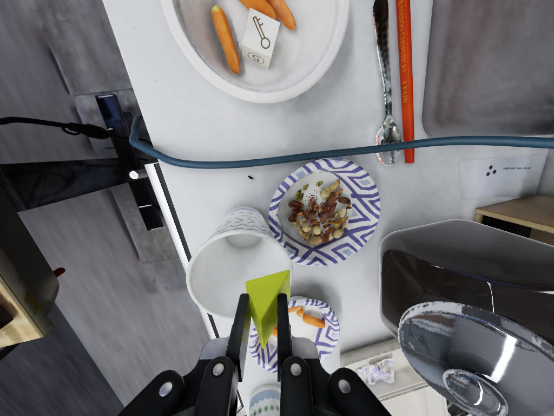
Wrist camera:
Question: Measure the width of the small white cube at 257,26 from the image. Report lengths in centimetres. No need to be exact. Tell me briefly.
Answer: Measured across, the small white cube at 257,26 comes to 3 centimeters.

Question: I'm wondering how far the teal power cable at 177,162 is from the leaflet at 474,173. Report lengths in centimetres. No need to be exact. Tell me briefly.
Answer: The distance from the leaflet at 474,173 to the teal power cable at 177,162 is 44 centimeters.

